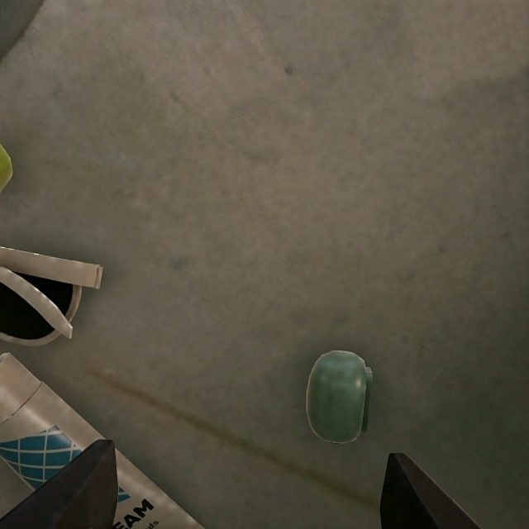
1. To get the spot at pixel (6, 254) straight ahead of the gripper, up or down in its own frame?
Down.
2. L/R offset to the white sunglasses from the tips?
Left 86 mm.
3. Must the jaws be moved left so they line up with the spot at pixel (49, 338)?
Yep.
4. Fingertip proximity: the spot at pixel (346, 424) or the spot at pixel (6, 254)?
The spot at pixel (346, 424).
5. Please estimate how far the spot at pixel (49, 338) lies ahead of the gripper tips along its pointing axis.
121 mm.
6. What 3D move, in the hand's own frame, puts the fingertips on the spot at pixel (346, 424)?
Right 32 mm; down 71 mm; forward 96 mm.
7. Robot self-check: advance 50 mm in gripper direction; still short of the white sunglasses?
Yep.
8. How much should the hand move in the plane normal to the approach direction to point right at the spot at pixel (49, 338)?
Left 86 mm; down 50 mm.
